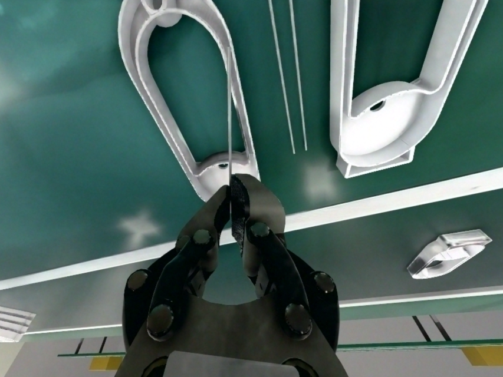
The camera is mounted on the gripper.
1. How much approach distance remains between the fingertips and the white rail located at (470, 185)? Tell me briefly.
Approximately 0.043 m.
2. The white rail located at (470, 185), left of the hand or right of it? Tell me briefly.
Right, judging by the image.
